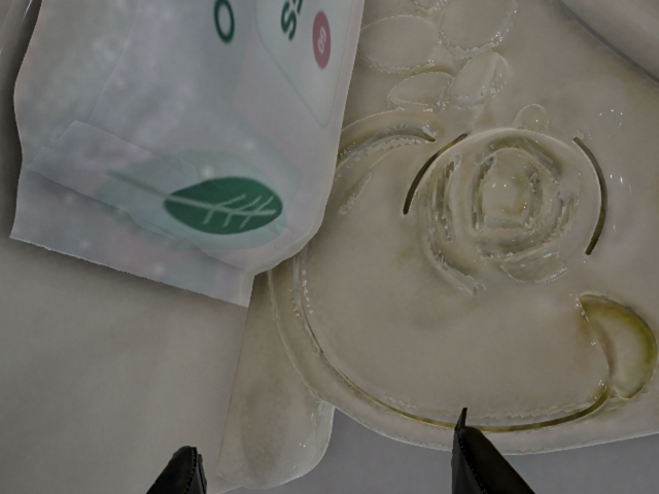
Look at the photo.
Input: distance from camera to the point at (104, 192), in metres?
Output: About 0.127 metres.
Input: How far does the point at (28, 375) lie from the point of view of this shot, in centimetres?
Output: Close to 13.2 centimetres.
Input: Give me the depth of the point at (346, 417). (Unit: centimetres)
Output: It's 26.0 centimetres away.
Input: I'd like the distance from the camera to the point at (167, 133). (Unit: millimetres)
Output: 118 millimetres.
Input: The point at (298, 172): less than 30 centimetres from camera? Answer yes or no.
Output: yes
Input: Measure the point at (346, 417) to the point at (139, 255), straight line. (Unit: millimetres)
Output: Estimated: 149 millimetres.
